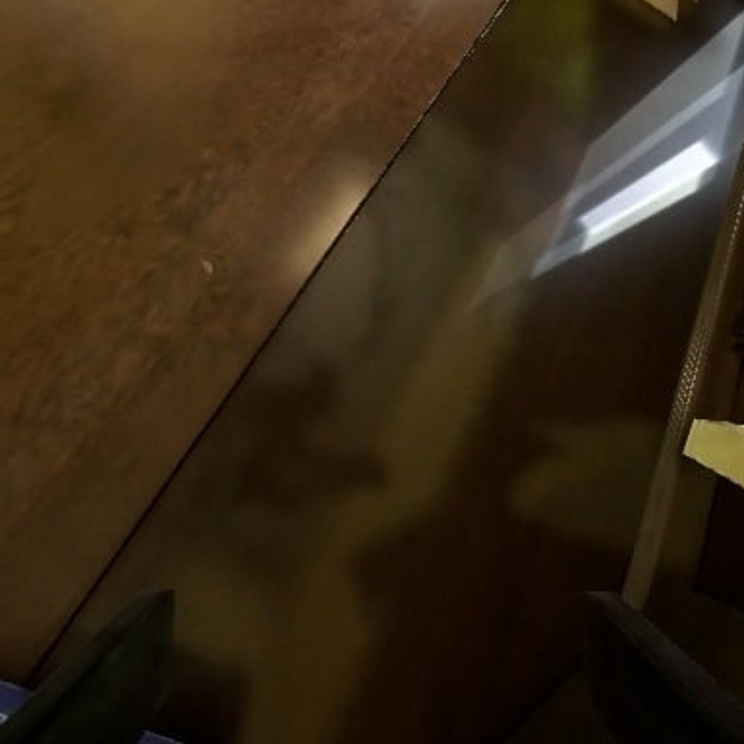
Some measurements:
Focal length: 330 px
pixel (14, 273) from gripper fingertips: 0.199 metres
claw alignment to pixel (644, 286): 0.176 metres right, 0.113 metres up
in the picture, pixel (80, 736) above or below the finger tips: below
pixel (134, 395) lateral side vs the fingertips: left
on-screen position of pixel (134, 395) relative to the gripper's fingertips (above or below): above
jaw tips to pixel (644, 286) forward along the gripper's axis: 0.118 metres
